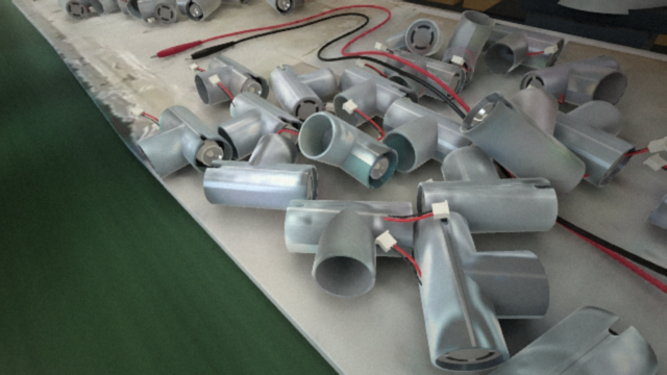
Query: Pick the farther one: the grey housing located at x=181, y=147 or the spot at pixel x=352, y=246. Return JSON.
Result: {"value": "grey housing located at x=181, y=147"}
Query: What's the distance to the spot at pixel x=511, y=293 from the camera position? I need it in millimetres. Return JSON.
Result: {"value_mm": 153}
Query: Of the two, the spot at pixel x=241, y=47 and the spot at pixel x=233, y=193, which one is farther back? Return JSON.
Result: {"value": "spot at pixel x=241, y=47"}
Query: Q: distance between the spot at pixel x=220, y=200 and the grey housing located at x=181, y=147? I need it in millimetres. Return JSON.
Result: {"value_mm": 68}
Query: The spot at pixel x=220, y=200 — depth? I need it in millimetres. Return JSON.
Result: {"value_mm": 230}
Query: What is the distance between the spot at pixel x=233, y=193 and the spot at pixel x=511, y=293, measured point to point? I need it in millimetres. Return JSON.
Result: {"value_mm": 171}
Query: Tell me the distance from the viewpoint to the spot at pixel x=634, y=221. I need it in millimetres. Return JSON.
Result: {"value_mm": 209}
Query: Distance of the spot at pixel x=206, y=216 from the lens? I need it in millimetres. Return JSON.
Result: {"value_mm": 243}
